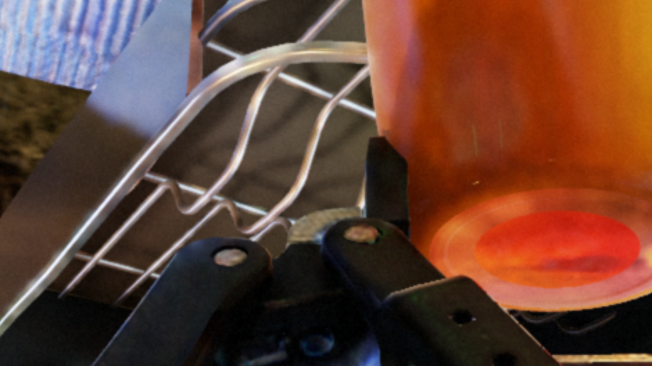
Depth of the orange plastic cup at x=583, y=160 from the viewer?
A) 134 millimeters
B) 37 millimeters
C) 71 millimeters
A
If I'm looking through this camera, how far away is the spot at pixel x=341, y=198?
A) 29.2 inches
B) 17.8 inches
B
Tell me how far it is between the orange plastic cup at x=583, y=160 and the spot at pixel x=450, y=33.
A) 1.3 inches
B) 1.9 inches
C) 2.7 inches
A
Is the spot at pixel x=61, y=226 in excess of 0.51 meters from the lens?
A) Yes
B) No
B
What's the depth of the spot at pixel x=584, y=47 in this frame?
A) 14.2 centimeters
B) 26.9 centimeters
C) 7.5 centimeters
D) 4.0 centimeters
A
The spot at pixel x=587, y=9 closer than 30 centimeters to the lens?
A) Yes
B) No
A
